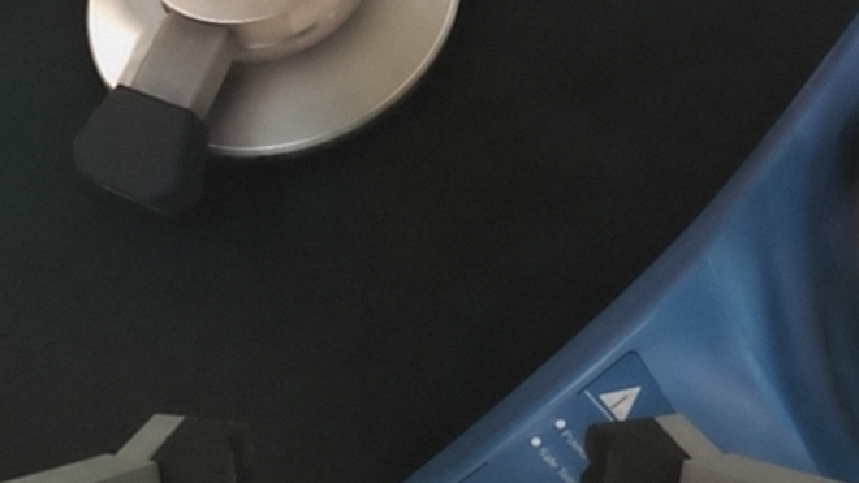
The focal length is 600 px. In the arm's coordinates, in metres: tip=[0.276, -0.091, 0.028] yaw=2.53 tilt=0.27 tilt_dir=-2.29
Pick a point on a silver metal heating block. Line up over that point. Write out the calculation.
Silver metal heating block: at (216, 34)
Where the gripper would land: (404, 390)
Error right in the image ≈ -0.059 m
Error up in the image ≈ 0.105 m
Image right, in the arm's axes = (cos(yaw), sin(yaw)) = (cos(2.53), sin(2.53)) = (-0.819, 0.574)
Image up, in the arm's axes = (-sin(yaw), cos(yaw)) = (-0.574, -0.819)
Move = error right × image right + error up × image up = -0.059 × (-0.819, 0.574) + 0.105 × (-0.574, -0.819) = (-0.012, -0.120) m
New position = tip + move = (0.276, -0.091) + (-0.012, -0.120) = (0.264, -0.211) m
Distance to move = √((-0.012)² + (-0.120)²) = 0.121 m
Lined up to begin with (within 0.02 m)? 0.121 ≥ 0.02, so no
